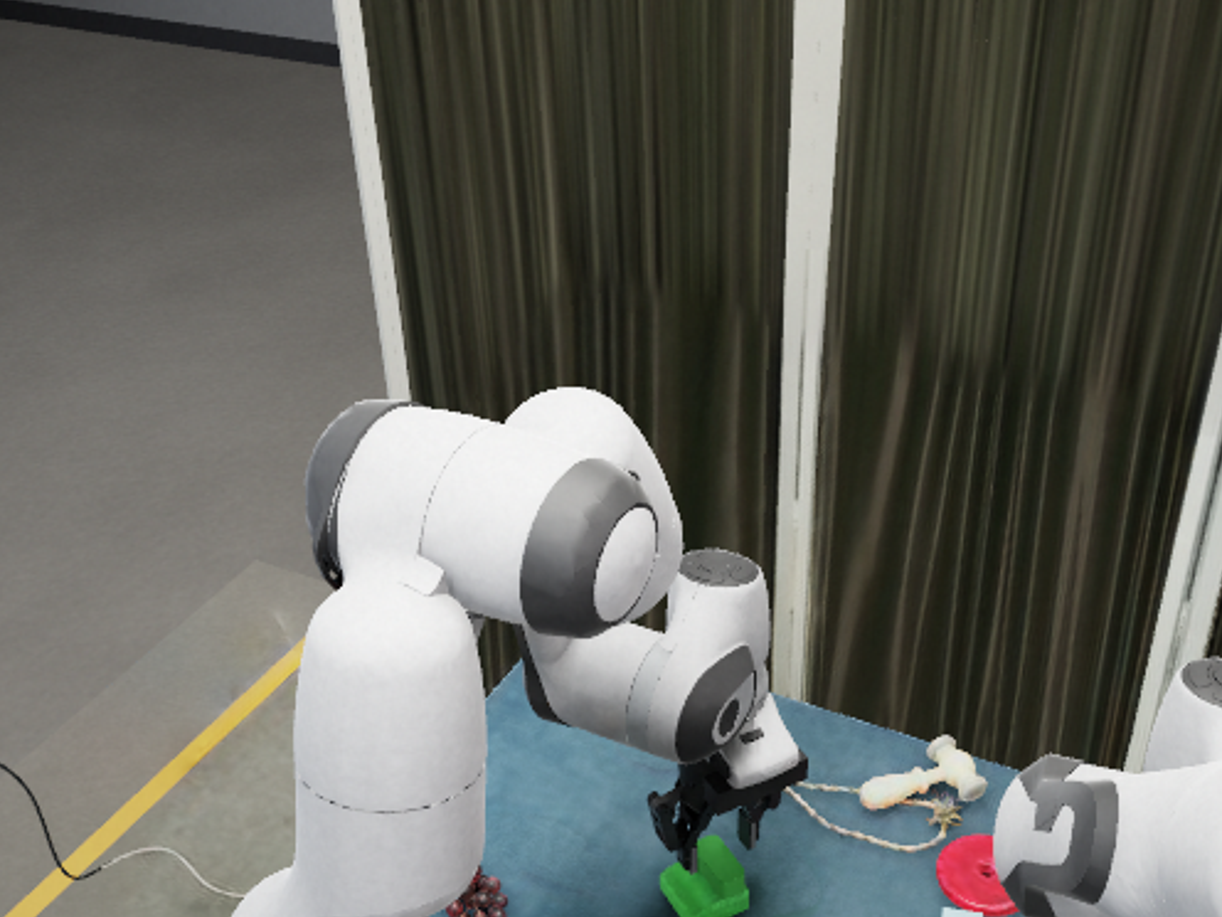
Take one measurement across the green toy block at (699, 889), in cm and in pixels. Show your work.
Physical span ≈ 7.7 cm
Opposite edges: (674, 907), (740, 862)
Span in pixels = sqrt((740 - 674)^2 + (907 - 862)^2) = 80 px
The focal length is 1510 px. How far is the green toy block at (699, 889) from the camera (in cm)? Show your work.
Depth = focal length * physical span / span in pixels = 1510 * 7.7 / 80 = 145.3 cm
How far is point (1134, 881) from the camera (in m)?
0.707
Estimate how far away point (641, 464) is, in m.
0.956
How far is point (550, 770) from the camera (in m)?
1.618
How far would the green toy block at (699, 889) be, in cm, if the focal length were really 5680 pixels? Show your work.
Depth = focal length * physical span / span in pixels = 5680 * 7.7 / 80 = 546.7 cm
